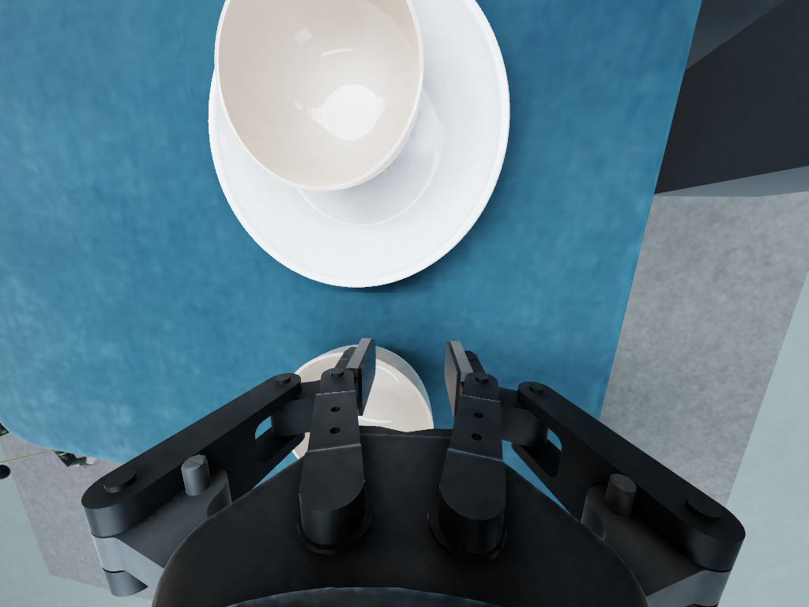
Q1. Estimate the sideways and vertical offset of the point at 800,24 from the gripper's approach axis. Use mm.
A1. Right 306 millimeters, up 223 millimeters.

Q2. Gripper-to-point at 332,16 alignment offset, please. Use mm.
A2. Left 51 millimeters, up 193 millimeters.

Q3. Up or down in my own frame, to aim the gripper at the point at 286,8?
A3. Up.

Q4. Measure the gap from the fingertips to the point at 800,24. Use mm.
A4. Approximately 409 millimeters.

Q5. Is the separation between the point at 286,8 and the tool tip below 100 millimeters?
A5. No.

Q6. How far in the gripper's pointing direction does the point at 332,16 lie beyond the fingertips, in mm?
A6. Approximately 78 millimeters.

